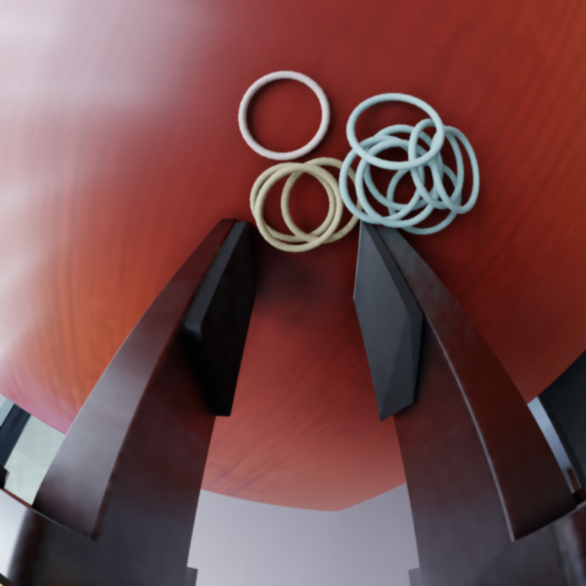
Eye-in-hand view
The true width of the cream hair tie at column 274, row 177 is 20 mm.
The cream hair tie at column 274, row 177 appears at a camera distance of 57 mm.
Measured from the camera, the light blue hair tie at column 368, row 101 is 51 mm away.
